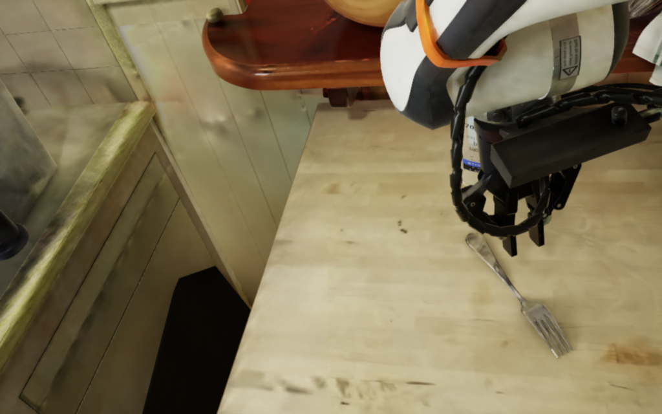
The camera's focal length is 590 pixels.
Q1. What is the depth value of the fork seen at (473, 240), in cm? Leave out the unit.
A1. 79.8

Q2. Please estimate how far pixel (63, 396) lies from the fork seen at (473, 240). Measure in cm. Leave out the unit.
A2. 73.8

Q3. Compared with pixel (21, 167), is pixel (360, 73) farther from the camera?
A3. Nope

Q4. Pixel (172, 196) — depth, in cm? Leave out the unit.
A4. 135.3

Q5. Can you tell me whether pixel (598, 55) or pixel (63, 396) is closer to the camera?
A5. pixel (598, 55)

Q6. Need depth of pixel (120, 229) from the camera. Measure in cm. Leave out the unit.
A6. 116.8

